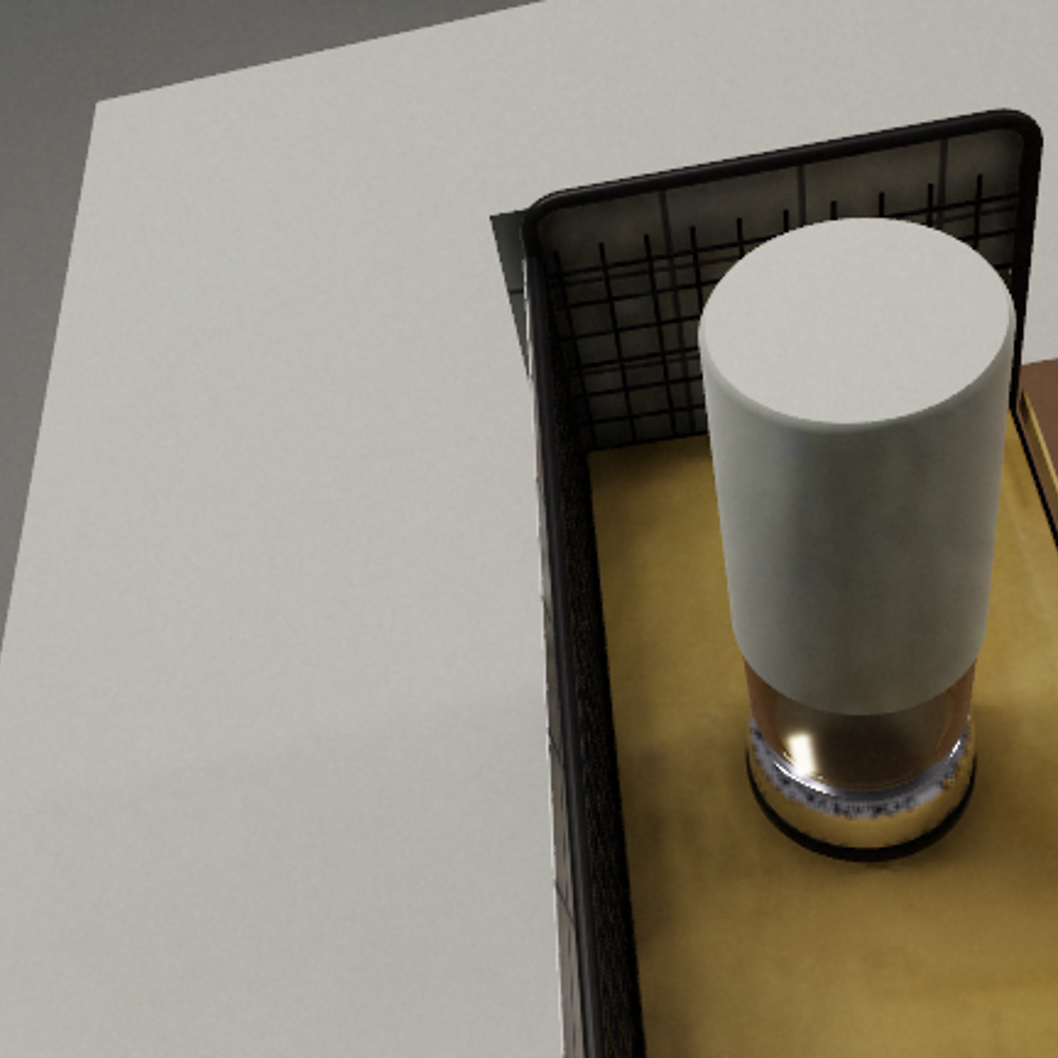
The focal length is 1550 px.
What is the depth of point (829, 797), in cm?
44.1
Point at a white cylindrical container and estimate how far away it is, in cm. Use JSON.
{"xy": [902, 432], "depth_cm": 31.4}
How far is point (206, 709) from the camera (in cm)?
74.4
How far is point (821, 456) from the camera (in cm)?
32.3
